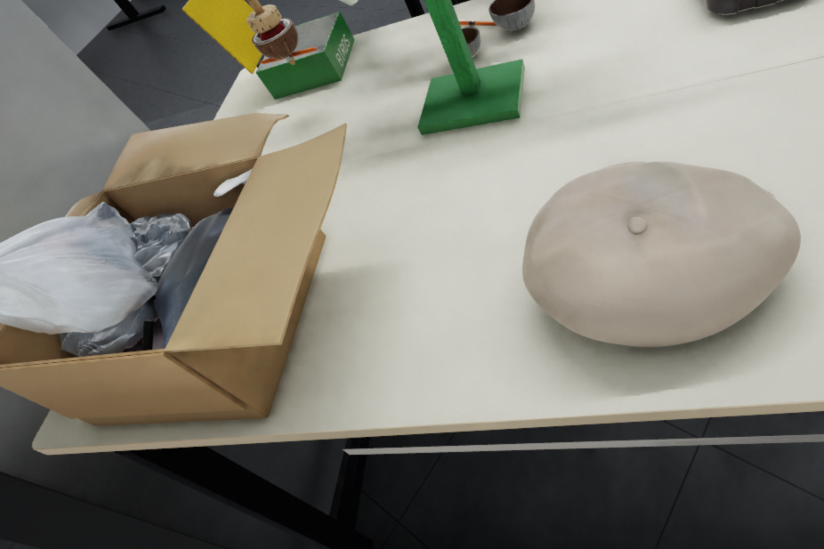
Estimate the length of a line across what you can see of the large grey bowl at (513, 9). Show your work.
True size ~ 7.3 cm
Edges: (491, 18), (534, 4)
Size in pixels = sqrt((534 - 491)**2 + (18 - 4)**2) = 45 px
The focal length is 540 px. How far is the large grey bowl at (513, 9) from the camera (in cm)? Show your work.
Depth = focal length * true size / size in pixels = 540 * 7.3 / 45 = 87.6 cm
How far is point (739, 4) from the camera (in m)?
0.722
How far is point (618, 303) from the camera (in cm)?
42.4
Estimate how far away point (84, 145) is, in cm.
84.2
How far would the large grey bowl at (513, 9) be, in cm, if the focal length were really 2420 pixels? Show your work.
Depth = focal length * true size / size in pixels = 2420 * 7.3 / 45 = 392.6 cm
